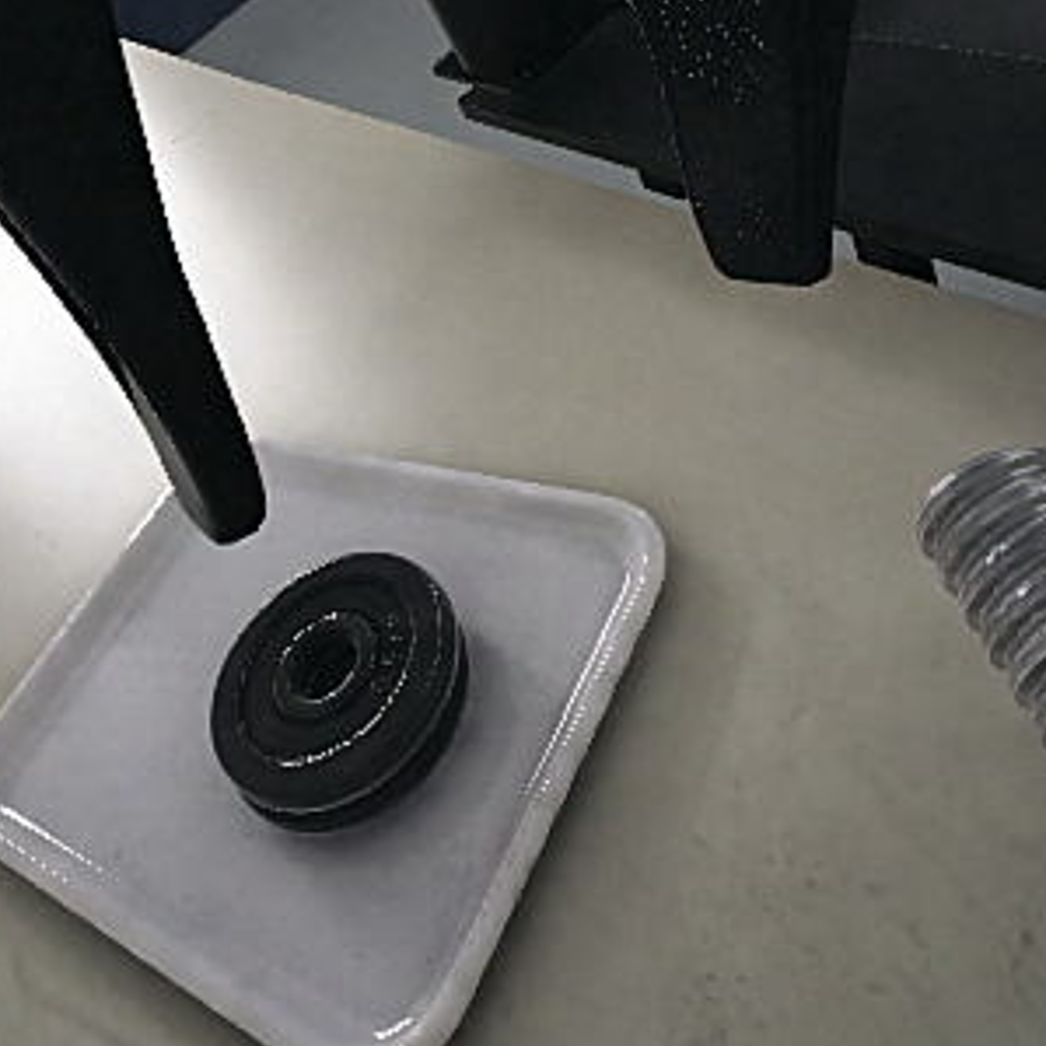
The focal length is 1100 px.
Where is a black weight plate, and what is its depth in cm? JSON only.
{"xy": [313, 750], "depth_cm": 35.0}
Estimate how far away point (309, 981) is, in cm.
32.6
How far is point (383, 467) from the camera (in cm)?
45.8
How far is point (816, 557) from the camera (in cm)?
35.2
